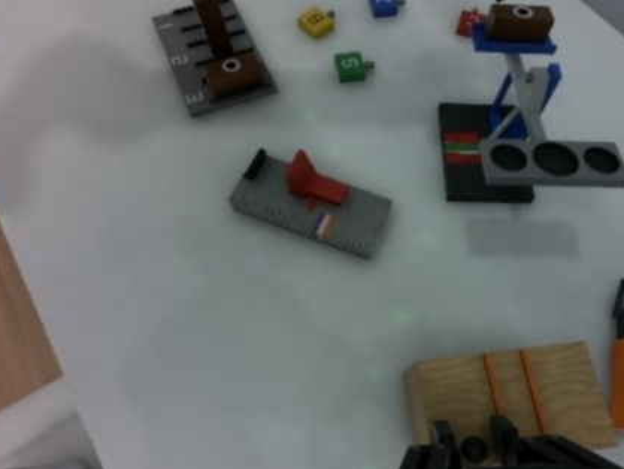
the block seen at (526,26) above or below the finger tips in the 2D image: above
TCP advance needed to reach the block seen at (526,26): 3.9 inches
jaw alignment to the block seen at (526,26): right 2.5 inches; up 10.2 inches
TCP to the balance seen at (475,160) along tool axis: 5.2 inches
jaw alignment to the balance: right 1.4 inches; up 6.8 inches
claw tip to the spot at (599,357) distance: 5.7 inches
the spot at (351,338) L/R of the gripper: left
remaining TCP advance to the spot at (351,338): 3.1 inches
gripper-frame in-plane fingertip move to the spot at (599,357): right 4.5 inches; up 0.8 inches
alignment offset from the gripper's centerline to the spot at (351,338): left 2.5 inches; up 1.3 inches
